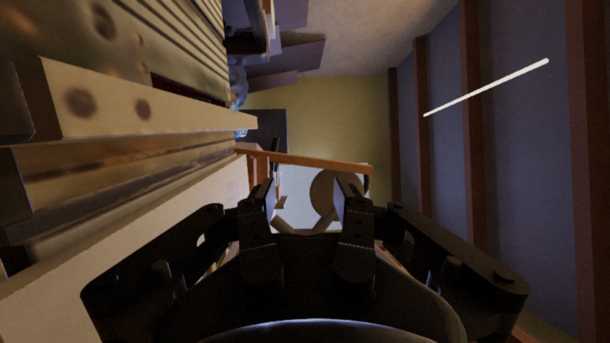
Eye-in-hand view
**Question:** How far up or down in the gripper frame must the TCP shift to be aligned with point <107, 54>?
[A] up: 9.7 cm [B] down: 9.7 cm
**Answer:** [A]

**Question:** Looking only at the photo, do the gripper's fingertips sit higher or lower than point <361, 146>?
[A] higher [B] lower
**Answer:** [B]

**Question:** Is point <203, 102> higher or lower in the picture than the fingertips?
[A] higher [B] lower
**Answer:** [A]

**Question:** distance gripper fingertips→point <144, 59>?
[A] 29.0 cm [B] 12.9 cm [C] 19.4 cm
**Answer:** [C]

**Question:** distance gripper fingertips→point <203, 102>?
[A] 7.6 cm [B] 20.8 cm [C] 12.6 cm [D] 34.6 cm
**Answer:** [C]

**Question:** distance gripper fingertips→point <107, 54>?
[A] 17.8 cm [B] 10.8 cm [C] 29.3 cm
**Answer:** [A]

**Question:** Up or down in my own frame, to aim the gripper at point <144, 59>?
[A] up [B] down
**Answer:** [A]

